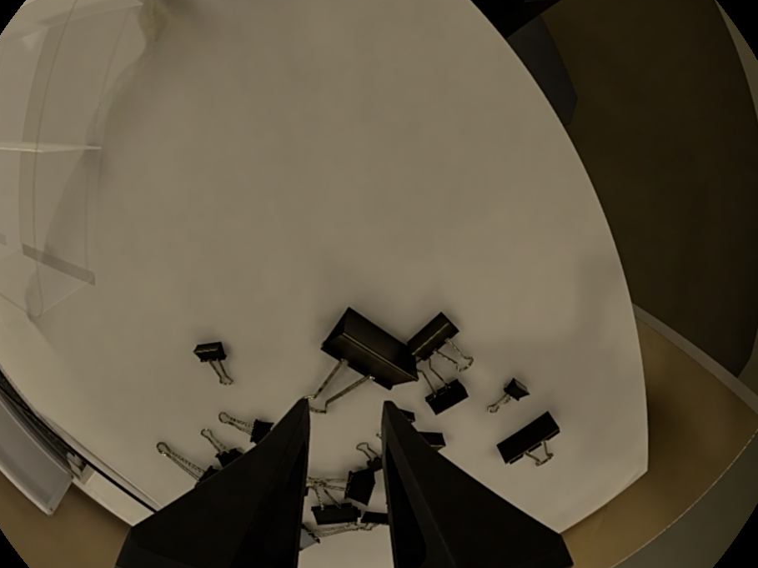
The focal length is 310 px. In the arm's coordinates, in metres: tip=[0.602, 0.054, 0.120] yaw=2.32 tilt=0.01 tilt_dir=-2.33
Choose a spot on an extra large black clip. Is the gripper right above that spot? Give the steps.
Extra large black clip: pixel (368, 350)
Where the gripper would land: (347, 339)
Gap right in the image: about 0.010 m
Gap up in the image: about -0.007 m
Image right, in the arm's axes = (cos(yaw), sin(yaw)) = (cos(2.32), sin(2.32)) = (-0.681, 0.732)
Image up, in the arm's axes = (-sin(yaw), cos(yaw)) = (-0.732, -0.681)
Move = gap right * image right + gap up * image up = 0.010 * (-0.681, 0.732) + (-0.007) * (-0.732, -0.681) = (-0.002, 0.012) m
Target = tip + move = (0.602, 0.054) + (-0.002, 0.012) = (0.600, 0.066) m
Distance to move = sqrt((-0.002)^2 + 0.012^2) = 0.012 m
Lined up (within 0.02 m)? 0.012 < 0.02, so yes
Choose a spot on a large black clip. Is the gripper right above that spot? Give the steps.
Large black clip: pixel (361, 488)
Where the gripper would land: (347, 339)
Gap right in the image: about 0.012 m
Gap up in the image: about -0.157 m
Image right, in the arm's axes = (cos(yaw), sin(yaw)) = (cos(2.32), sin(2.32)) = (-0.681, 0.732)
Image up, in the arm's axes = (-sin(yaw), cos(yaw)) = (-0.732, -0.681)
Move = gap right * image right + gap up * image up = 0.012 * (-0.681, 0.732) + (-0.157) * (-0.732, -0.681) = (0.107, 0.116) m
Target = tip + move = (0.602, 0.054) + (0.107, 0.116) = (0.709, 0.170) m
Distance to move = sqrt(0.107^2 + 0.116^2) = 0.158 m
Lined up (within 0.02 m)? 0.158 >= 0.02, so no
